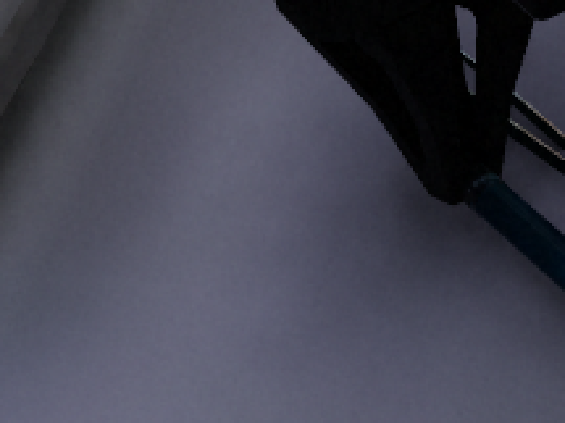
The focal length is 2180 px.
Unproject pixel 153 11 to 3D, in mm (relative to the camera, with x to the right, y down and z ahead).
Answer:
(-44, -69, 758)

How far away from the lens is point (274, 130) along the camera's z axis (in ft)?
2.316

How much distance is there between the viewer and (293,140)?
70.1 cm

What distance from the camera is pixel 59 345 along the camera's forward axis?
2.105 ft

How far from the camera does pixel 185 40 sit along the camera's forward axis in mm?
745

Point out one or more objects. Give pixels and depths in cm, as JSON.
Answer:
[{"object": "blue pen", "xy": [487, 206], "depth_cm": 64.1}]

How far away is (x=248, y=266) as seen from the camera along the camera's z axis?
2.163 ft

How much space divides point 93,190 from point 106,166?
0.012 metres

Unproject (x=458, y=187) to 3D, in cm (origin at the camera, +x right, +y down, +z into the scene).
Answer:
(5.2, -0.7, 64.7)

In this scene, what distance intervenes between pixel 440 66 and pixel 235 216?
97 millimetres

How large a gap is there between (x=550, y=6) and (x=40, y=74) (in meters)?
0.252

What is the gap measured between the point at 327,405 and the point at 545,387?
0.203ft

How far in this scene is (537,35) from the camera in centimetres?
73.0

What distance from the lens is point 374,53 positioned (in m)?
0.610

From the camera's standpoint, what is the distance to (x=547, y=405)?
1.990ft
